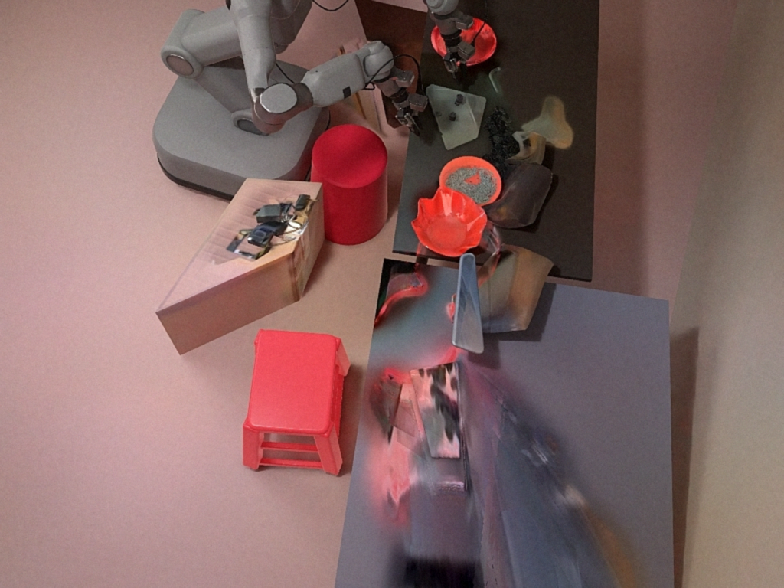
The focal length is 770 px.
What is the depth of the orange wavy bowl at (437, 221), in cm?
236.7
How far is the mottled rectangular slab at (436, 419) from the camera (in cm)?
219.4
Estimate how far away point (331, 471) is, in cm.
262.2
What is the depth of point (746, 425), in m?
2.018
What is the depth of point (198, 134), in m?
2.874
